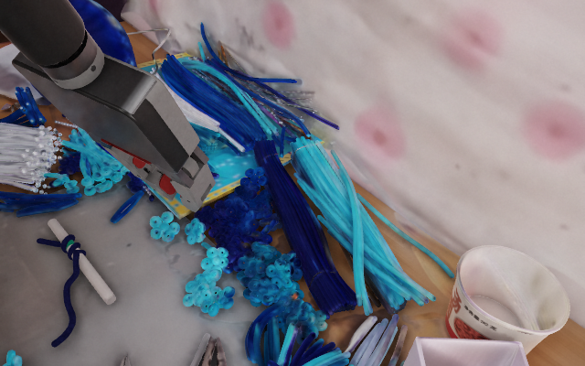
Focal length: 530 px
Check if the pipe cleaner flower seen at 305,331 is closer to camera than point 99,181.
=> Yes
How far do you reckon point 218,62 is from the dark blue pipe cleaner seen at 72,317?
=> 0.542 metres
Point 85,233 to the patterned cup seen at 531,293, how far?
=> 0.542 metres
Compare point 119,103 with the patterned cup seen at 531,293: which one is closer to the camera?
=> Point 119,103
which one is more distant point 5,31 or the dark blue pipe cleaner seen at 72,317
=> The dark blue pipe cleaner seen at 72,317
